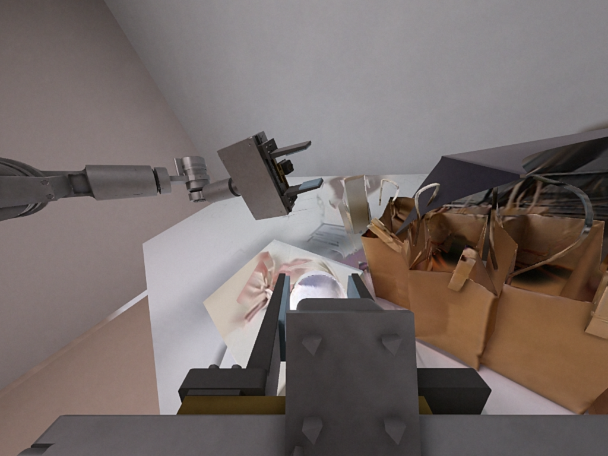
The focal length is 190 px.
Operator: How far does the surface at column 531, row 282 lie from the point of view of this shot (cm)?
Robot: 25.4
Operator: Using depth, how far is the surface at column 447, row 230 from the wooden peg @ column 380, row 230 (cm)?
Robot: 10.2
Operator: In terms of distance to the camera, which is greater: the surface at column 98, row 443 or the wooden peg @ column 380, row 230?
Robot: wooden peg @ column 380, row 230
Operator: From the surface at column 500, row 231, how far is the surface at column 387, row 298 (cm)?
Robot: 19.5
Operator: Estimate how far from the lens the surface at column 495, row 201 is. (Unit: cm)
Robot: 17.8
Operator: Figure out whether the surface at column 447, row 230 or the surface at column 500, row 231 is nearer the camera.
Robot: surface at column 500, row 231
